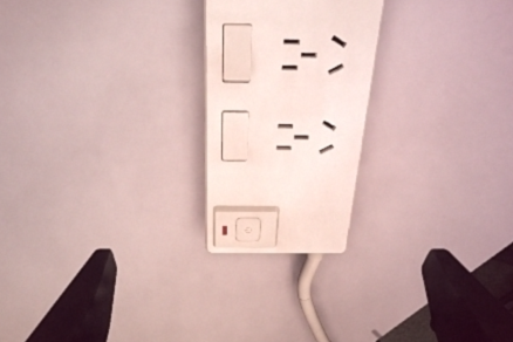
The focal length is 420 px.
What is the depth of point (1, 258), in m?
0.29
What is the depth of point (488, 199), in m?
0.28
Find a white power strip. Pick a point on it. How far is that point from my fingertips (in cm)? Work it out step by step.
Where the fingertips would meet: pixel (269, 259), depth: about 11.9 cm
White power strip: pixel (265, 162), depth: about 23.6 cm
Ahead = object depth - fingertip depth = 23.6 - 11.9 = 11.7 cm
Right of the fingertips: about 0.9 cm
Down from the fingertips: about -2.2 cm
Total distance = sqrt(ahead^2 + right^2 + down^2) = sqrt(11.7^2 + 0.9^2 + (-2.2)^2) = 11.9 cm
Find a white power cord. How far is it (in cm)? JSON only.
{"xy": [319, 330], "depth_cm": 30.8}
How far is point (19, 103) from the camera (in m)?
0.25
